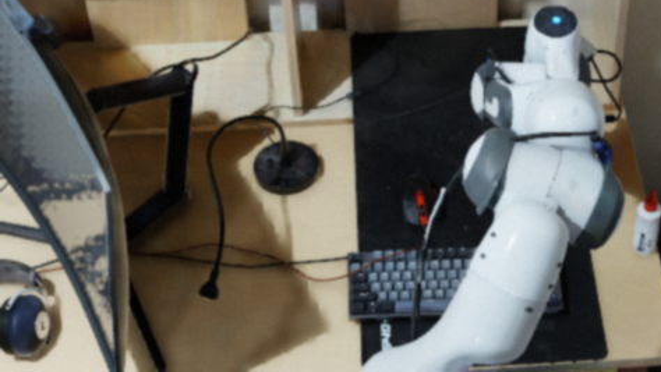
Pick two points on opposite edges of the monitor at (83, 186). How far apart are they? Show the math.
True size ≈ 30.2 cm
Edges: (11, 186), (188, 186)
Apparent size = 188 - 11 = 177 px
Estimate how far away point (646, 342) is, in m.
2.446
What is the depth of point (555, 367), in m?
2.421
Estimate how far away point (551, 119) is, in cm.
197.1
